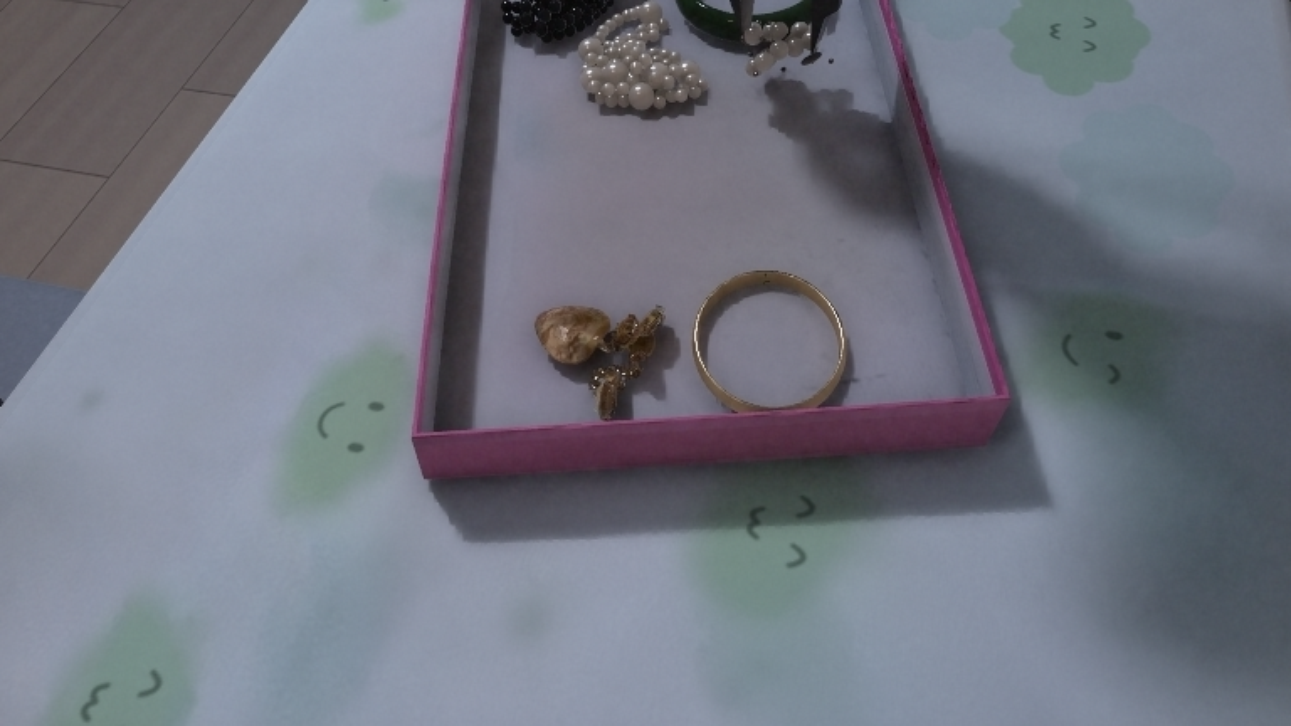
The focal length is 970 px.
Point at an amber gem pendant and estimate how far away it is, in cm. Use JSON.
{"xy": [569, 326], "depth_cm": 35.5}
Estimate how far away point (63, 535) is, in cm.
33.5
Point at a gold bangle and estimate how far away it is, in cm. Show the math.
Pixel: (732, 283)
Edges: (692, 345), (845, 336)
Size in pixels = sqrt((845 - 692)**2 + (345 - 336)**2) = 153 px
True size ~ 5.6 cm
Depth = focal length * true size / size in pixels = 970 * 5.6 / 153 = 35.5 cm
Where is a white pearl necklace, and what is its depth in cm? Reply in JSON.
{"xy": [616, 71], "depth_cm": 43.7}
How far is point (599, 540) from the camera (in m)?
0.321
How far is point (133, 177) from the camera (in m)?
1.216
